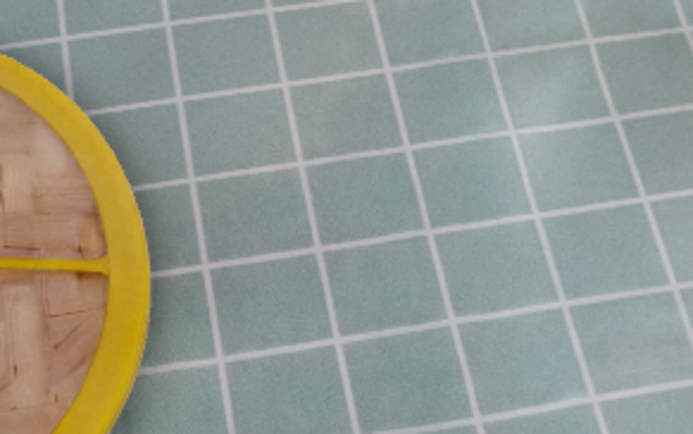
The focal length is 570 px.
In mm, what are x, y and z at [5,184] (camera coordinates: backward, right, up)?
(-196, -126, 13)

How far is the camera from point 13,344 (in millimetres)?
175

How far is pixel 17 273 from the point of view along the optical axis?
0.609 feet

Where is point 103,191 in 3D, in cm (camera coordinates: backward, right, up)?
(-21.1, -9.4, 1.1)

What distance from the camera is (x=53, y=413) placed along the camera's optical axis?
17.6 cm

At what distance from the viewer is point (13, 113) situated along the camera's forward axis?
21.5 cm

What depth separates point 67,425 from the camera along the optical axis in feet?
0.573

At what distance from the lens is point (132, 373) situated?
0.192 metres

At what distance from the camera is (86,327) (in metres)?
0.189

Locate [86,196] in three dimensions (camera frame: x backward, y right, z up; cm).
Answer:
(-21.0, -10.1, 0.9)

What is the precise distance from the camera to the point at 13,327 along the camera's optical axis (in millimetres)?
177

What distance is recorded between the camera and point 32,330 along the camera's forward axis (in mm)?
179
